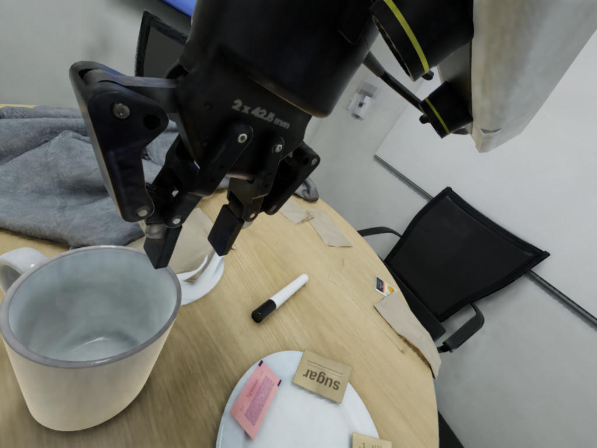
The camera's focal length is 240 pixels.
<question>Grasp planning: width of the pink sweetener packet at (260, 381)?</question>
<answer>Approximately 0.035 m.</answer>
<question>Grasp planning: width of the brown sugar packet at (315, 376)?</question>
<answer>Approximately 0.045 m.</answer>
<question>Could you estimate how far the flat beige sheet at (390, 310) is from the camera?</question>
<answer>Approximately 0.505 m.</answer>
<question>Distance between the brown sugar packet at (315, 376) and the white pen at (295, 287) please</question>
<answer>Approximately 0.135 m.</answer>
